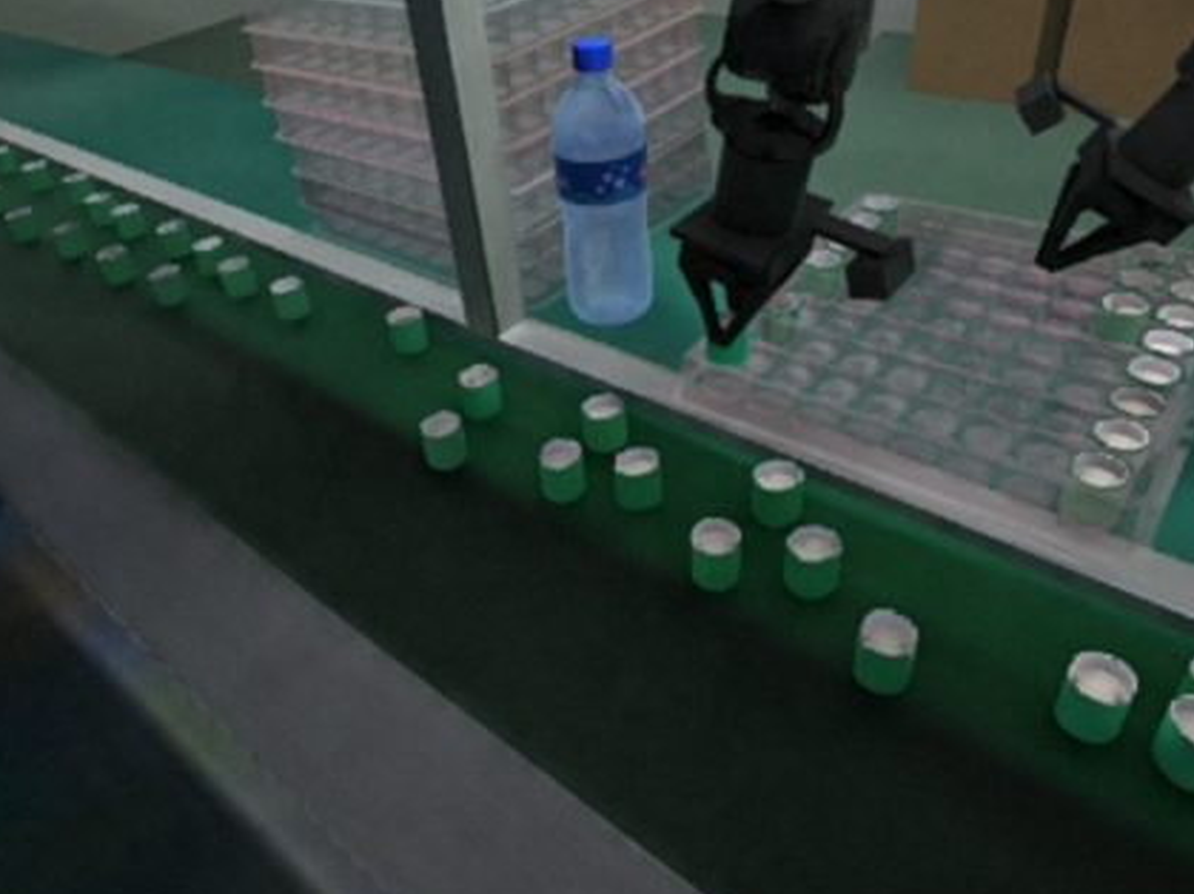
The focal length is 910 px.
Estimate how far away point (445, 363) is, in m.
0.802
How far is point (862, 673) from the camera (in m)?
0.486
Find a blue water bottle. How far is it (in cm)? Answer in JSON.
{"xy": [608, 132], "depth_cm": 68.5}
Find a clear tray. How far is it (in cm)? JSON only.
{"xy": [1021, 408], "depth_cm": 60.6}
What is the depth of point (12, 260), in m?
1.092
